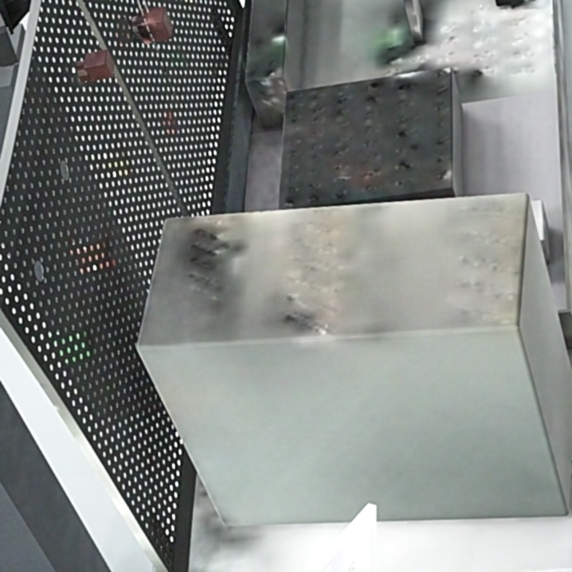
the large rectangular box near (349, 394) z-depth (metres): 2.23
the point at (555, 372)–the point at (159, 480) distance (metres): 0.49
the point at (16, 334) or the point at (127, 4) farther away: point at (127, 4)
